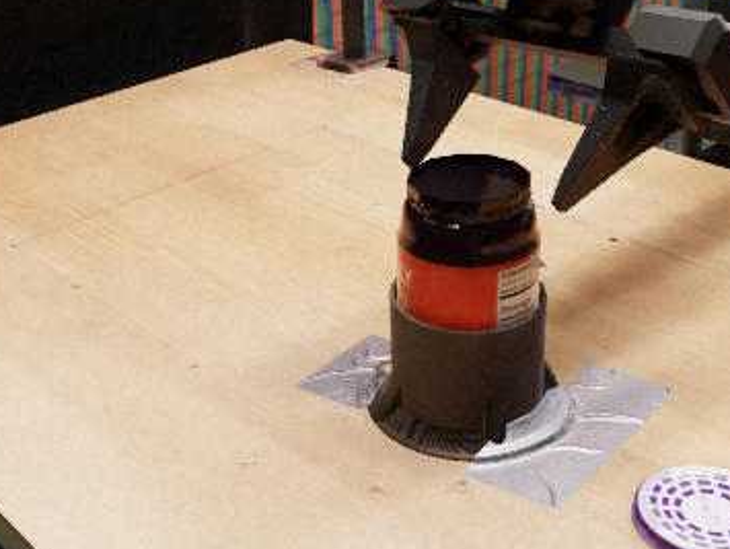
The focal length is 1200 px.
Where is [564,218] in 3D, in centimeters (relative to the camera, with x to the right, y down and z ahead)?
(13.6, -3.9, 85.8)

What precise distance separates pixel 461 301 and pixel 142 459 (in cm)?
18.3

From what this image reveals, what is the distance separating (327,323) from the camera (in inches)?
29.05

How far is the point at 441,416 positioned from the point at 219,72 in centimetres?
62.9

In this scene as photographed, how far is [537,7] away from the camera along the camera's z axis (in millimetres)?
631

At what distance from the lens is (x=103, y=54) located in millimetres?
1140

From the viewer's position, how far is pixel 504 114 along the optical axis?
3.408ft

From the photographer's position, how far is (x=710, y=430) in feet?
2.10

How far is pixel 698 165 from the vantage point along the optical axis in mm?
932

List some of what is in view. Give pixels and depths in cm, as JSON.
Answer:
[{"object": "jar", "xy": [482, 270], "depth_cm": 58.5}]

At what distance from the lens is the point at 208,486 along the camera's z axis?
600 mm

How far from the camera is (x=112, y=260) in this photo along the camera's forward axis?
2.685 ft

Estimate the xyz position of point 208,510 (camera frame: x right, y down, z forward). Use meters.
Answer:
(-0.076, 0.115, 0.583)

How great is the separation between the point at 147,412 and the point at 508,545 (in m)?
0.21
